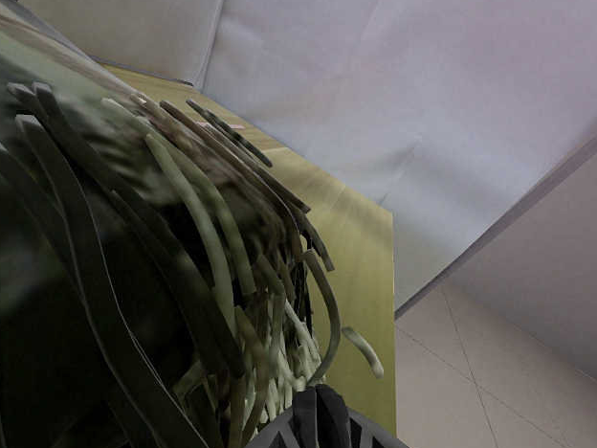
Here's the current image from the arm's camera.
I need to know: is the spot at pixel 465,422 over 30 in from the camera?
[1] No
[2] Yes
[2]
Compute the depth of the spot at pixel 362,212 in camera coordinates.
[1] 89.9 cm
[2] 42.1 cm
[2]
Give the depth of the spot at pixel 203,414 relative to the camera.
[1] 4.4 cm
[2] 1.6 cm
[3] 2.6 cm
[1]
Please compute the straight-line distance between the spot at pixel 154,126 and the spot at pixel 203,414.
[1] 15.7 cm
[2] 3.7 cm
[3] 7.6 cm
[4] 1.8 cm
[3]
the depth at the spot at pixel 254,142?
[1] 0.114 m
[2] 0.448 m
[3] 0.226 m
[2]
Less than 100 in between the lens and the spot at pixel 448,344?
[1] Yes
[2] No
[1]
